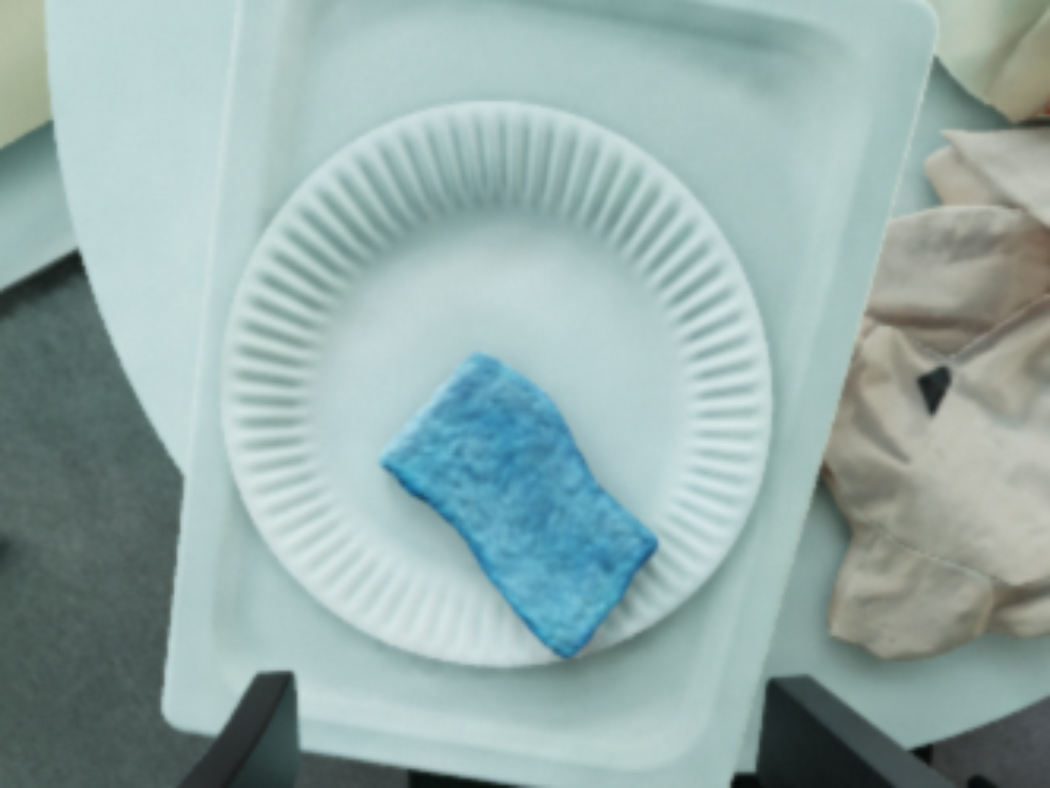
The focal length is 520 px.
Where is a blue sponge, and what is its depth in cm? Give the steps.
Location: (520, 473)
Endpoints: (433, 395), (619, 602)
Size in the image = √((619 - 433)² + (602 - 395)²) = 278 px
Real size ≈ 11.1 cm
Distance from the camera = focal length · real size / size in the image = 520 · 11.1 / 278 = 20.8 cm
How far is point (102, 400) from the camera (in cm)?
110.9
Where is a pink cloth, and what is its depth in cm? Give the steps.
Location: (937, 431)
Endpoints: (991, 133), (991, 632)
Size in the image = 632 - 133 = 499 px
Real size ≈ 33.7 cm
Distance from the camera = focal length · real size / size in the image = 520 · 33.7 / 499 = 35.1 cm
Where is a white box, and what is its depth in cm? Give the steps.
Location: (520, 17)
Endpoints: (202, 295), (834, 414)
Size in the image = √((834 - 202)² + (414 - 295)²) = 643 px
Real size ≈ 26.7 cm
Distance from the camera = focal length · real size / size in the image = 520 · 26.7 / 643 = 21.6 cm
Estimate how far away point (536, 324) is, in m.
0.215
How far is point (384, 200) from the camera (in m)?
0.204
